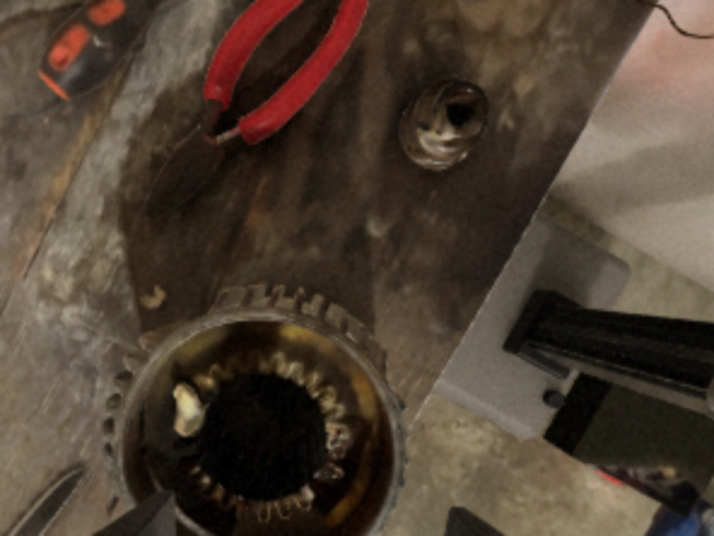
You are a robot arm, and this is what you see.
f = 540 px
**Am I right that the small stepped cylinder at pixel (x=435, y=141) is wider than 10 centimeters? True or false?**
False

**From the camera's point of view, which is nearer: the ribbed metal cylinder at pixel (x=309, y=525) or the red pliers? Answer in a sentence.**
When the ribbed metal cylinder at pixel (x=309, y=525) and the red pliers are compared by distance to the camera, the closer is the ribbed metal cylinder.

**From the camera, how far is the small stepped cylinder at pixel (x=435, y=141)? Answer in a sentence.**
Measured from the camera, the small stepped cylinder at pixel (x=435, y=141) is 31.4 centimeters away.

